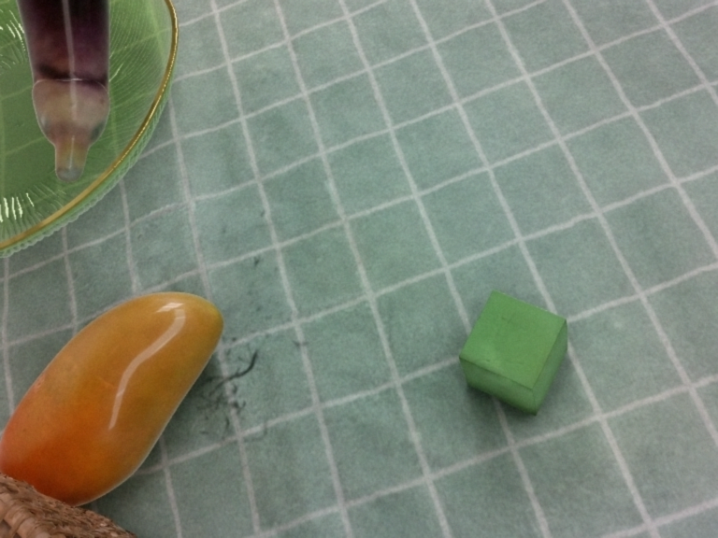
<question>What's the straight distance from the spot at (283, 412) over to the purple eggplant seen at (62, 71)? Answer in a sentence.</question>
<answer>I'd say 7.0 inches.</answer>
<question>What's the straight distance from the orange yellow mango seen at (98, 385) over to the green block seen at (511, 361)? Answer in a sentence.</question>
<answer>I'd say 7.0 inches.</answer>
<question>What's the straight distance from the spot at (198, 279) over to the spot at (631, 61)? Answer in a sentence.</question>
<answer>I'd say 10.1 inches.</answer>
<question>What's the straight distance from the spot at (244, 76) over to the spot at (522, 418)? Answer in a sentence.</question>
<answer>I'd say 10.6 inches.</answer>
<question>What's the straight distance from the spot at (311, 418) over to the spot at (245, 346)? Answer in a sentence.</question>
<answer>I'd say 2.1 inches.</answer>
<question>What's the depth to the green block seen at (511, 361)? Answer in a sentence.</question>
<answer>That's 13.2 inches.</answer>
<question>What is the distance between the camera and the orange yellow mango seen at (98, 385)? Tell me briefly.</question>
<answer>Estimated at 13.9 inches.</answer>
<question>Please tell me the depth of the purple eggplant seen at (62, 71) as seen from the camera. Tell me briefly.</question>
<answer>12.6 inches from the camera.</answer>
